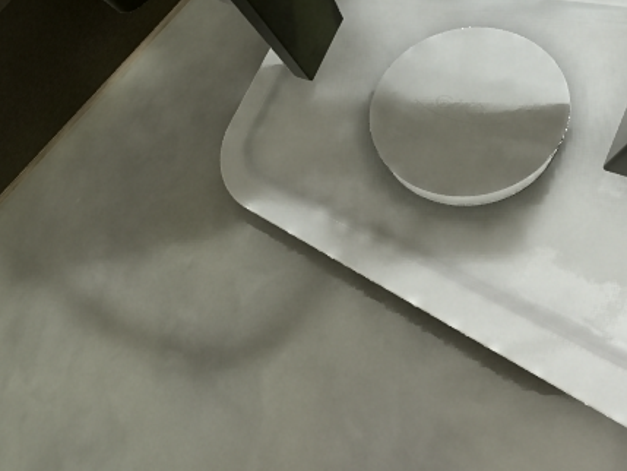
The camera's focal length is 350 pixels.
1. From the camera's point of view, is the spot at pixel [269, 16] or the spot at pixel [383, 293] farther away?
the spot at pixel [383, 293]
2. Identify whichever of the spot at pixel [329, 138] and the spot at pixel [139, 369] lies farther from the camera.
the spot at pixel [139, 369]
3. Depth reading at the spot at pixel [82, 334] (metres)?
0.196 metres
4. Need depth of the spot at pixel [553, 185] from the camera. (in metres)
0.089 metres
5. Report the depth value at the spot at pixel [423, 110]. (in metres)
0.093 metres
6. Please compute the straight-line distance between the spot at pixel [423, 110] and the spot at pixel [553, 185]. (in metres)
0.038 metres
